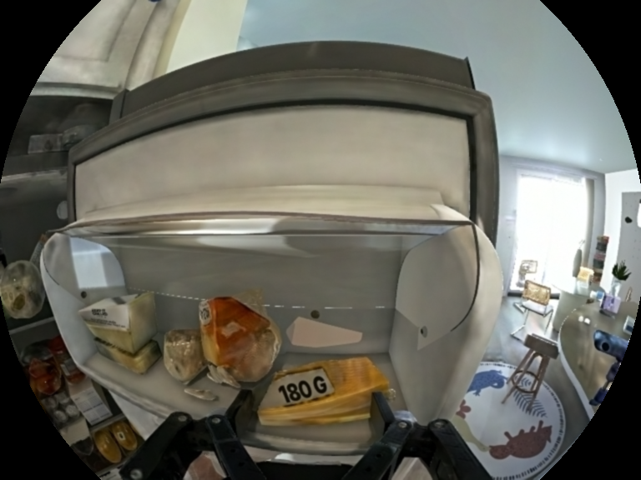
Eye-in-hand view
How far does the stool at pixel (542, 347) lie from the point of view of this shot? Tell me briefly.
94.2 centimetres from the camera.
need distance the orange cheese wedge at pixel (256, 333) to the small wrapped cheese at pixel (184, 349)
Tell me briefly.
Close to 7.4 centimetres.
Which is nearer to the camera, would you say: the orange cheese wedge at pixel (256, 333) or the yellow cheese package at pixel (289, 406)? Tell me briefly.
The yellow cheese package, by the look of it.
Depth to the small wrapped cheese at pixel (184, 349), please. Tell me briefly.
Estimated at 15.7 centimetres.
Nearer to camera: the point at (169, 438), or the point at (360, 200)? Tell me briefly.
The point at (169, 438).
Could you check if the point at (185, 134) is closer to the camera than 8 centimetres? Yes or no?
no
